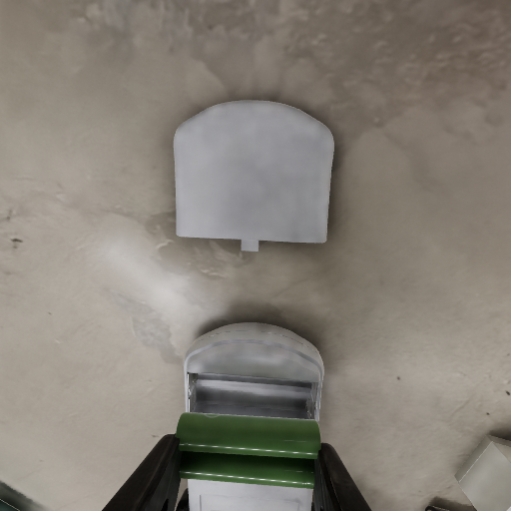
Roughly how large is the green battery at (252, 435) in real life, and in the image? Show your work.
Real span ~ 4.3 cm
Opposite edges: (175, 431), (322, 439)
Apparent span = sqrt((322 - 175)**2 + (439 - 431)**2) = 147 px
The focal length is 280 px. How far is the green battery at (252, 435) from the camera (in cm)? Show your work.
Distance from the camera = focal length * real span / apparent span = 280 * 4.3 / 147 = 8.2 cm
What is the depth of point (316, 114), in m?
0.087
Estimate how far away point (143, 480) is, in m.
0.067
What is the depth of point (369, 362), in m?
0.115
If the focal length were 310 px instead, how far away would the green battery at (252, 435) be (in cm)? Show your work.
Distance from the camera = focal length * real span / apparent span = 310 * 4.3 / 147 = 9.1 cm
